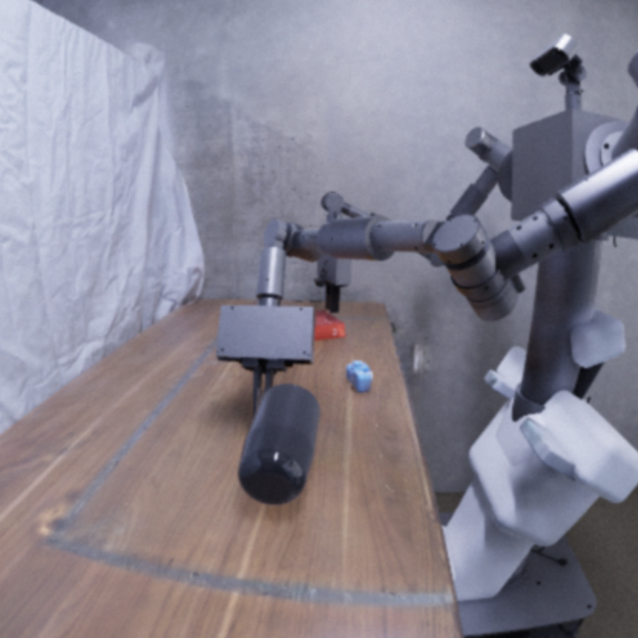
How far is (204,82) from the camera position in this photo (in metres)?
1.413

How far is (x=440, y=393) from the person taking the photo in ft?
5.475

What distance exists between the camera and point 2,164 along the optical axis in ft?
1.935

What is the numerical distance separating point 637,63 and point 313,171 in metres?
1.217

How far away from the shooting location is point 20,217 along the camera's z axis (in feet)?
2.165

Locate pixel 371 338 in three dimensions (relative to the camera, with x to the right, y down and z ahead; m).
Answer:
(0.146, 0.053, 1.183)

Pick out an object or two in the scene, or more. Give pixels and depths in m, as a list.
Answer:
- dark grey container (290, 431): 0.515 m

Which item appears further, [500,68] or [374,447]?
[500,68]

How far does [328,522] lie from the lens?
48.8 centimetres

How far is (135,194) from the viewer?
116.1cm

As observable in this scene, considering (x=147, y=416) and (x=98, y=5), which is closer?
(x=147, y=416)

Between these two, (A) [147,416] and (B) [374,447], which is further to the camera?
(A) [147,416]

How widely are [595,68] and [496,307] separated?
1.543 m

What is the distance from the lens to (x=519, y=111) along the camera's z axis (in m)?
1.352

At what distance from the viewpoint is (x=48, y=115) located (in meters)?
0.701

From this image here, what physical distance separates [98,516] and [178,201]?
120.7cm

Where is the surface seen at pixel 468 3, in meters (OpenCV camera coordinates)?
(0.574, -1.179, 1.247)

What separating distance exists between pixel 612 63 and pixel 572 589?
6.129 ft
